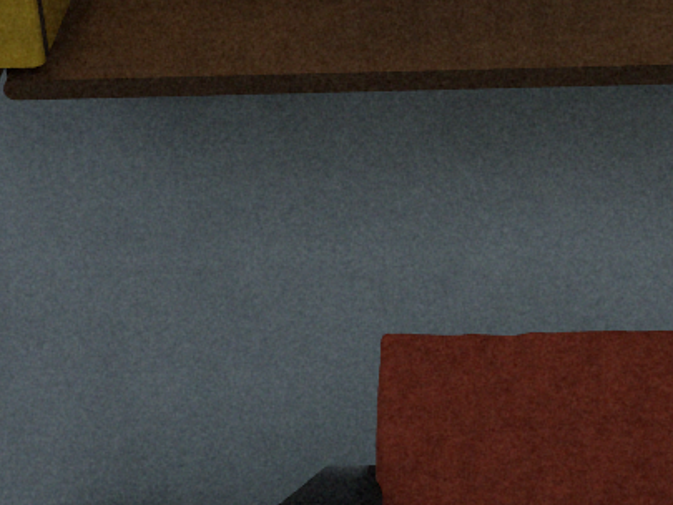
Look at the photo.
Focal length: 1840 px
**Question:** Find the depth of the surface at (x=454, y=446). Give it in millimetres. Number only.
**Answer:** 167

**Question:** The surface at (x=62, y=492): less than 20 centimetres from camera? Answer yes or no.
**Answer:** no

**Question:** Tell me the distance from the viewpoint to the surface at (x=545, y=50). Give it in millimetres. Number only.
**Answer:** 208

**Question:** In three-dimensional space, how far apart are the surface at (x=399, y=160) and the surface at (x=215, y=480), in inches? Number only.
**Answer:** 2.8

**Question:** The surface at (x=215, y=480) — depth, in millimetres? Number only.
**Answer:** 315

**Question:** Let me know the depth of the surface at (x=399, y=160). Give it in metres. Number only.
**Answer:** 0.280

